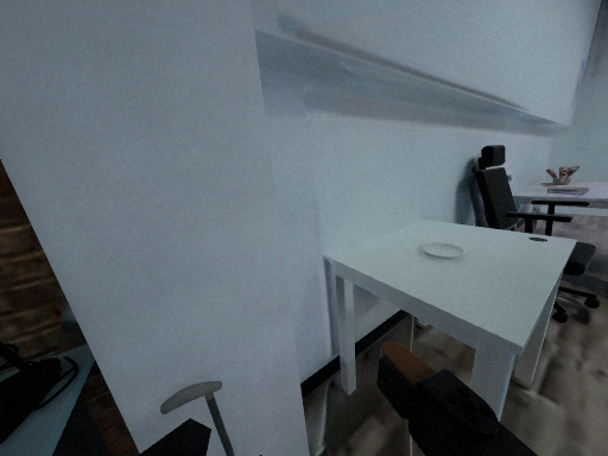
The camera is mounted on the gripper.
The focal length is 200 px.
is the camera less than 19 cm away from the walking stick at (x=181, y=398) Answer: no
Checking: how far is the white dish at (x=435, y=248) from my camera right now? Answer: ~81.3 cm
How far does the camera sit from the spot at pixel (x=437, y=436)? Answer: ~8.9 cm
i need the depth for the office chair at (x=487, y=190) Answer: ~147.6 cm
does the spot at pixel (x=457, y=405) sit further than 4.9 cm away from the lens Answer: yes
